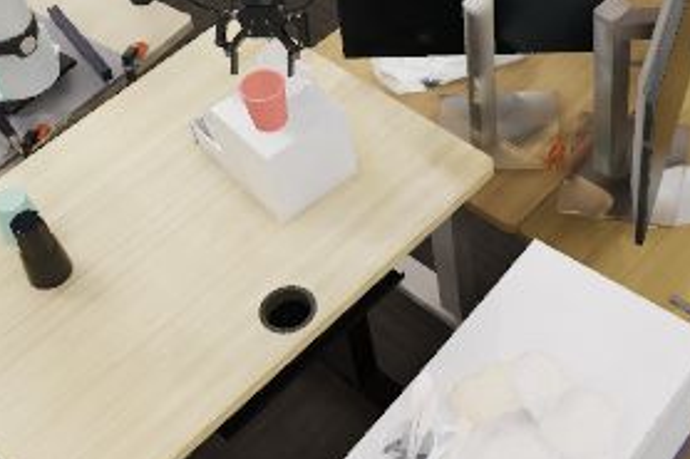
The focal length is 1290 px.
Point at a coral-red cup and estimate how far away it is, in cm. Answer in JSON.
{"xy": [261, 95], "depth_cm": 212.1}
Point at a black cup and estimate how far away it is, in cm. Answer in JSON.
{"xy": [35, 254], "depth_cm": 206.5}
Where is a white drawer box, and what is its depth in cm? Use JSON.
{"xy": [321, 164], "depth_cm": 217.2}
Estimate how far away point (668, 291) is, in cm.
224.2
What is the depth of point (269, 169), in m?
2.084
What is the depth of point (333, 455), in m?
2.872
